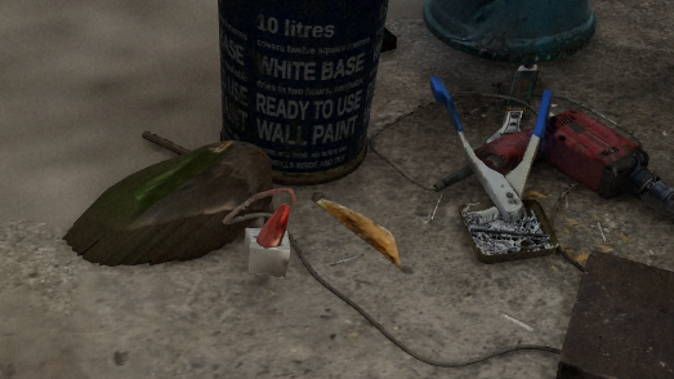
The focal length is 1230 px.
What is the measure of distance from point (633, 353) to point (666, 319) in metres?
0.082

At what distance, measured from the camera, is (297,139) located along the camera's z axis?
154.4 cm

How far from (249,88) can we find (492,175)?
327 millimetres

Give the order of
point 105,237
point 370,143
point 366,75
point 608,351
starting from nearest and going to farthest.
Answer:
point 608,351, point 105,237, point 366,75, point 370,143

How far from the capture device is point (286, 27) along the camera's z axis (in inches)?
56.85

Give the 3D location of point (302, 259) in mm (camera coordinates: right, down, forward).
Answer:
(-41, 83, 1447)

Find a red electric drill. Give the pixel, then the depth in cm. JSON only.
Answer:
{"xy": [575, 142], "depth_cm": 159.7}

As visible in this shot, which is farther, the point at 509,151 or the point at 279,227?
the point at 509,151

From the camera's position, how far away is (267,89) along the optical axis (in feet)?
4.938

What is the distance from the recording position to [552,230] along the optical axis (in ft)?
4.987

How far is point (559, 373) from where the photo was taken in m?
1.269

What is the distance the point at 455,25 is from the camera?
1894mm

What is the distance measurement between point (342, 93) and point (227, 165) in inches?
7.01

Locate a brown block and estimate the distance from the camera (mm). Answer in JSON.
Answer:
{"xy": [634, 303], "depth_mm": 1361}

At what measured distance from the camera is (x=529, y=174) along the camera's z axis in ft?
5.165

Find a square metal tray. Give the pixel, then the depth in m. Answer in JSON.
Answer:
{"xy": [500, 259], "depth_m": 1.481}

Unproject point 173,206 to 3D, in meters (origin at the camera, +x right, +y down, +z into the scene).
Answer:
(-0.189, 0.020, 1.421)

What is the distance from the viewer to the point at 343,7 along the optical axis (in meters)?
1.437

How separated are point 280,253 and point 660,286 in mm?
434

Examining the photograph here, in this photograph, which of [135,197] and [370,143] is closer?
[135,197]
